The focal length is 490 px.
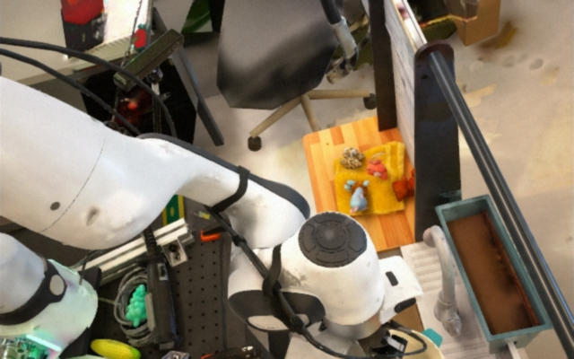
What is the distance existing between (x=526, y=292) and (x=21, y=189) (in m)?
0.760

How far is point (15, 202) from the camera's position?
14.95 inches

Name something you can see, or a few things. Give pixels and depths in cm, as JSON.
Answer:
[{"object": "handheld enabling switch", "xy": [155, 305], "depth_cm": 89.6}, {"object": "gray faucet spout", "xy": [430, 234], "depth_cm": 87.8}, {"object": "reddish-brown plush toy", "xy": [404, 188], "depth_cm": 111.9}, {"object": "gray faucet lever", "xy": [447, 315], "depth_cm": 90.6}, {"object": "pink toy", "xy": [372, 170], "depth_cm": 114.3}]

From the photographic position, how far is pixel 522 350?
4.677 ft

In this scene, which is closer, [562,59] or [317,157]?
[317,157]

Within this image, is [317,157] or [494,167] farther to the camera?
[317,157]

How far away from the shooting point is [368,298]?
0.546 metres

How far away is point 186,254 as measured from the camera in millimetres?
996

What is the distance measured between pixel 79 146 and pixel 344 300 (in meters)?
0.309

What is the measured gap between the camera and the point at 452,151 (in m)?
0.847

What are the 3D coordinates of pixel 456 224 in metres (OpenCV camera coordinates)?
(0.321, 0.086, 0.935)

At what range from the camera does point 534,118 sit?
6.240ft

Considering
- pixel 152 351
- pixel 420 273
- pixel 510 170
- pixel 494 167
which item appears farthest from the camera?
pixel 510 170

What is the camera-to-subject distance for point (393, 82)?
115.8 cm

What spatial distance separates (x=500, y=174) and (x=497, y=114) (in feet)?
5.115

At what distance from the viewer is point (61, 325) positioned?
0.863 metres

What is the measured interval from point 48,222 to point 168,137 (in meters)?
0.157

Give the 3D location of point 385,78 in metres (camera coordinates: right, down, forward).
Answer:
(0.229, -0.235, 1.147)
